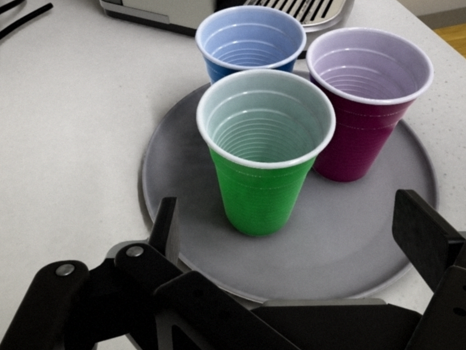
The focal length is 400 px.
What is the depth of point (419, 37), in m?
0.523
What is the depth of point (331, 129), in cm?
25.1
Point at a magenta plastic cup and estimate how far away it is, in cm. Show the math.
Pixel: (375, 63)
Endpoints: (306, 65), (393, 128)
Apparent size = sqrt((393 - 306)^2 + (128 - 65)^2) = 107 px
Actual size ≈ 8.4 cm
Distance = focal length * actual size / apparent size = 400 * 8.4 / 107 = 31.4 cm
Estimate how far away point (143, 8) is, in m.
0.538
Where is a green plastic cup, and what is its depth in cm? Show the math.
Pixel: (293, 123)
Endpoints: (222, 199), (290, 73)
Apparent size = sqrt((290 - 222)^2 + (199 - 73)^2) = 143 px
Actual size ≈ 10.8 cm
Distance = focal length * actual size / apparent size = 400 * 10.8 / 143 = 30.2 cm
